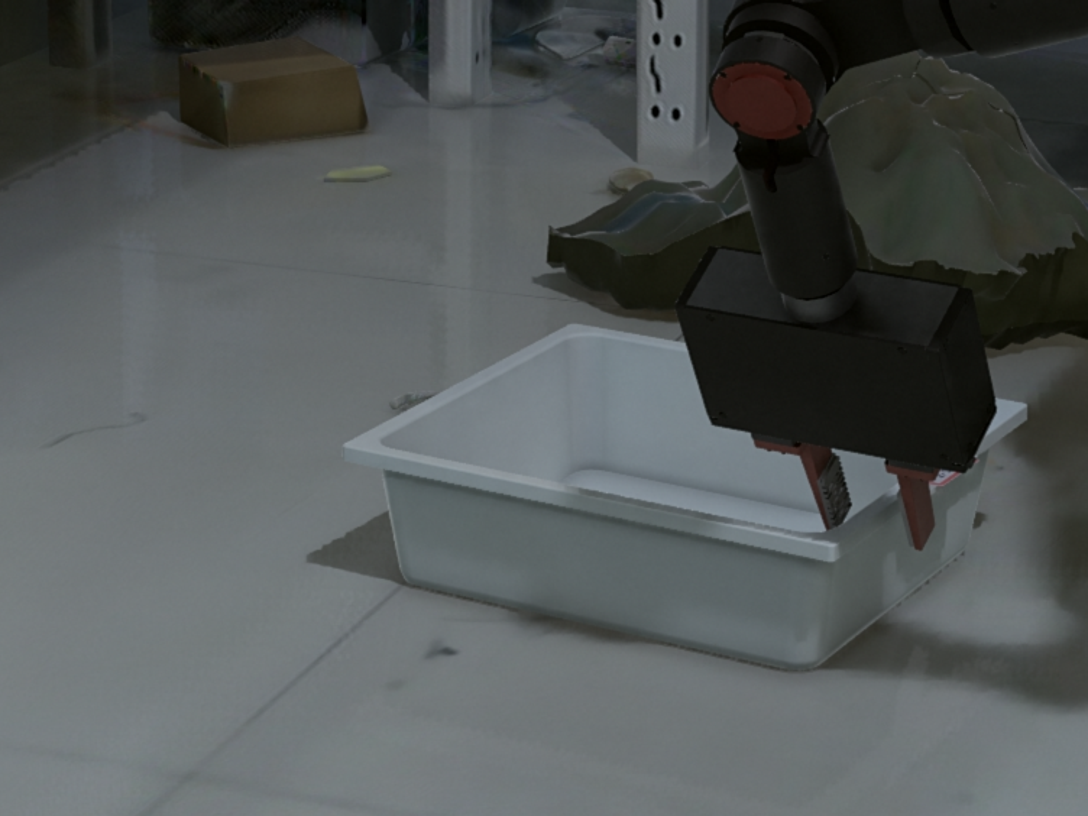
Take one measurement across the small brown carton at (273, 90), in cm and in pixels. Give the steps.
Actual size: about 15.3 cm
Endpoints: (179, 103), (358, 79)
Apparent size = sqrt((358 - 179)^2 + (103 - 79)^2) = 181 px
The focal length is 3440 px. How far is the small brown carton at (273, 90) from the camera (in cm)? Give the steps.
Depth = focal length * actual size / apparent size = 3440 * 15.3 / 181 = 290.8 cm
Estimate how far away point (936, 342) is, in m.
1.616
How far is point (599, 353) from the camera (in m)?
2.044
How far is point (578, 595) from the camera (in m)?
1.825
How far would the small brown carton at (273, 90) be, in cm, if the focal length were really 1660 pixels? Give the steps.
Depth = focal length * actual size / apparent size = 1660 * 15.3 / 181 = 140.3 cm
